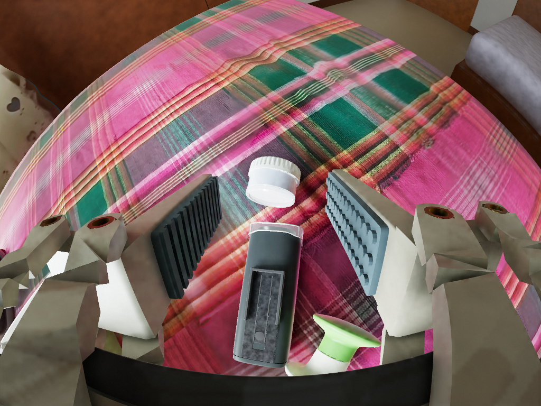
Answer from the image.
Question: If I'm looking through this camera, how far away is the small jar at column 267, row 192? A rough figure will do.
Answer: 0.12 m

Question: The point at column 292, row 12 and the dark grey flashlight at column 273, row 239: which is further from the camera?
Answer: the point at column 292, row 12

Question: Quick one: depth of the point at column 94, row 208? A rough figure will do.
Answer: 0.16 m

